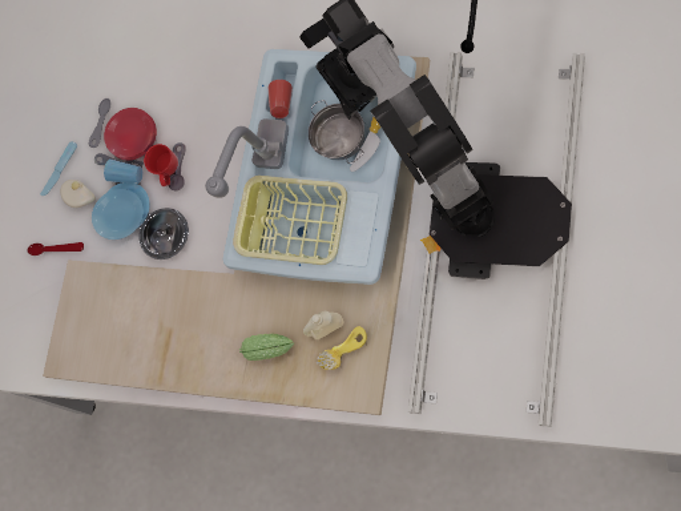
the grey utensil seen at column 177, row 185 z distance from camera: 7.4 ft
the silver pot lid seen at column 164, row 234 z-depth: 7.3 ft
camera-to-pixel column 270, row 272 distance: 6.7 ft
3D distance between the yellow dish rack seen at column 250, row 245 and the grey utensil seen at column 177, row 185: 0.8 ft
